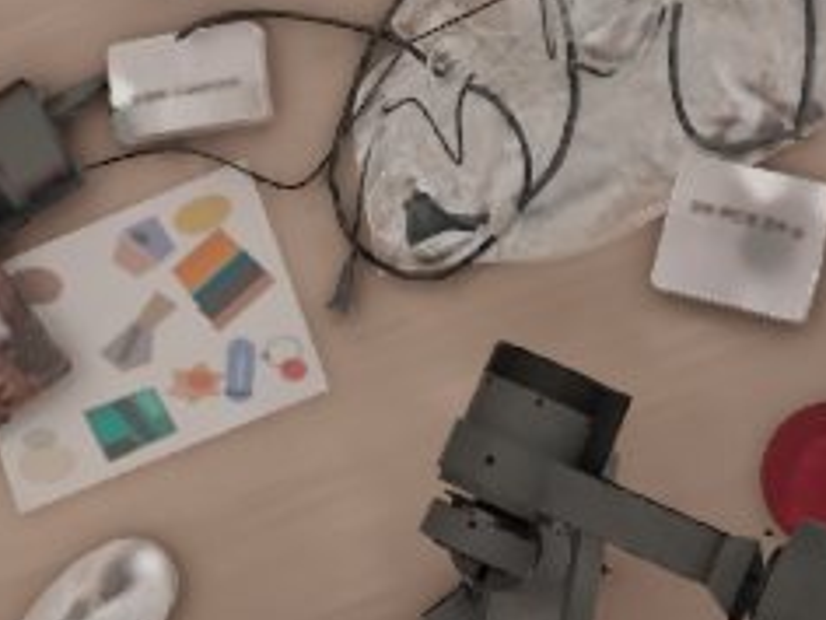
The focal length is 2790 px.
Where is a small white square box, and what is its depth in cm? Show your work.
Pixel: (764, 222)
Edge pixels: (667, 217), (821, 255)
Size in the image = √((821 − 667)² + (255 − 217)²) = 159 px
Real size ≈ 9.1 cm
Distance from the camera = focal length × real size / size in the image = 2790 × 9.1 / 159 = 159.7 cm
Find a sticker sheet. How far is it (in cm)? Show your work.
Pixel: (197, 260)
Edge pixels: (87, 227), (178, 450)
Size in the image = √((178 − 87)² + (450 − 227)²) = 241 px
Real size ≈ 15.3 cm
Distance from the camera = focal length × real size / size in the image = 2790 × 15.3 / 241 = 177.1 cm
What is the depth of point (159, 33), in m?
1.783
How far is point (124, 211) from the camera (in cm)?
176.1
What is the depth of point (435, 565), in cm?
165.7
